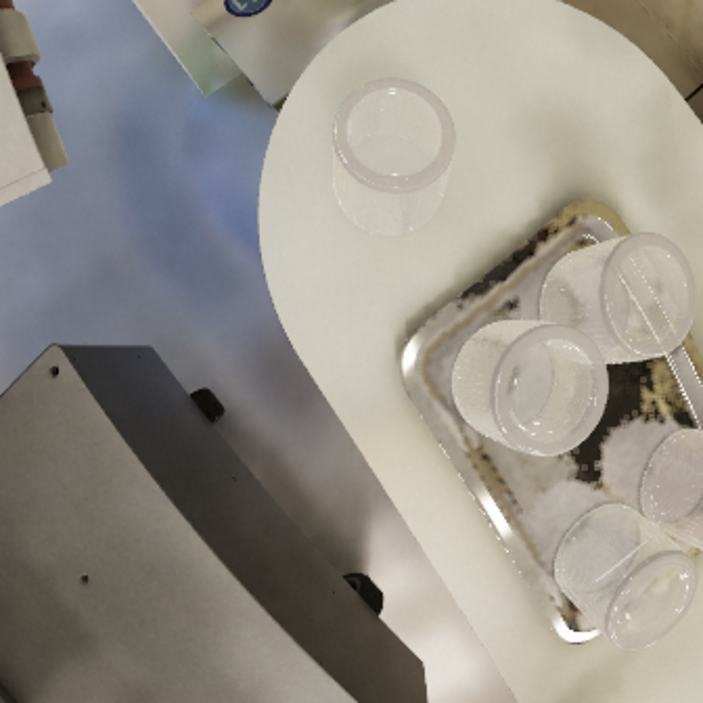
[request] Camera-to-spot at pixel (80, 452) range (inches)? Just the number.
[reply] 14.5
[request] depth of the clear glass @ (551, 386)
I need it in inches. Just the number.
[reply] 9.9
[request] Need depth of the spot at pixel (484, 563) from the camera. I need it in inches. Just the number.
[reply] 13.7
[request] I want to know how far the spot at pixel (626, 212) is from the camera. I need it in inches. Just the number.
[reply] 13.3
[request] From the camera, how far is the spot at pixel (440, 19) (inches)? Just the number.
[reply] 13.3
